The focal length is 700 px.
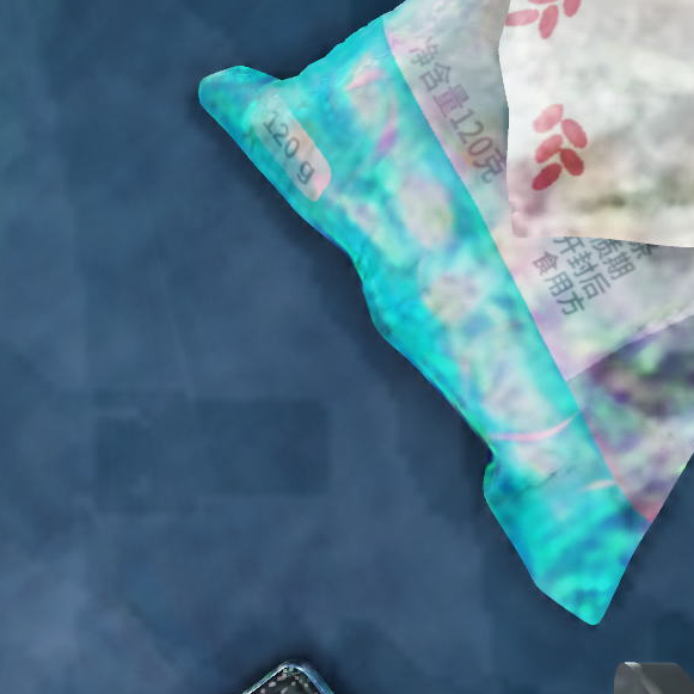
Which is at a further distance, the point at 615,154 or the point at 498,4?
the point at 498,4

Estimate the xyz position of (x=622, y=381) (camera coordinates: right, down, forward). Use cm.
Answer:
(6.2, 0.8, 15.8)

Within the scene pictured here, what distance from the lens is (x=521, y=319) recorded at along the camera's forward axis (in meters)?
0.160

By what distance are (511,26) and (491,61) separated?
0.084 feet

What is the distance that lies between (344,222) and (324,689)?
0.140 m

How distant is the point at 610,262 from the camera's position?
0.510 ft

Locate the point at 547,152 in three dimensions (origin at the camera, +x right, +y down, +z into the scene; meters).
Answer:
(0.037, -0.036, 0.131)

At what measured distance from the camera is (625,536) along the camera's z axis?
0.163m

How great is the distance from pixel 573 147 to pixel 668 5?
2.8cm

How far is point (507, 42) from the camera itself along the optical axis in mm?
137

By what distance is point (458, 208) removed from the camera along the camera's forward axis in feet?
0.526

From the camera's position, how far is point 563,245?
156 millimetres

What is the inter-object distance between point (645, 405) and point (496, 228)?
5.2cm

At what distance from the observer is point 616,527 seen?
163mm

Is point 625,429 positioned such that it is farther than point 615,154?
Yes

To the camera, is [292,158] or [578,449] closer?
[578,449]

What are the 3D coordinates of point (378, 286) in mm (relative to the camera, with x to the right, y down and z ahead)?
(8, -15, 177)

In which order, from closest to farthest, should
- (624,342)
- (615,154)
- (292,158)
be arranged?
(615,154) → (624,342) → (292,158)

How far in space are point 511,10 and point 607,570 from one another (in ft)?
0.405

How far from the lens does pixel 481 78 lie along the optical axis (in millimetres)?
162

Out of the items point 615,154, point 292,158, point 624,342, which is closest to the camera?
point 615,154

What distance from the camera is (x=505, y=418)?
0.166 meters

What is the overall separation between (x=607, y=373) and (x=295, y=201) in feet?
0.303
